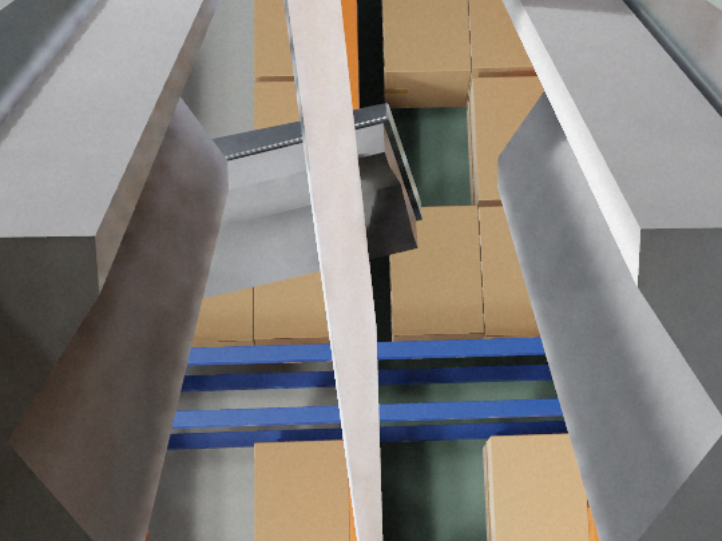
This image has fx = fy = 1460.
Which sits further from the lens, the spot at (558,50) or the spot at (693,502)?
Answer: The more distant is the spot at (558,50).
How far away from the viewer does the spot at (3,302) sit?
Answer: Maybe 2.5 inches.
I want to know how far the spot at (62,159) is from the spot at (23,405).
Answer: 0.5 inches
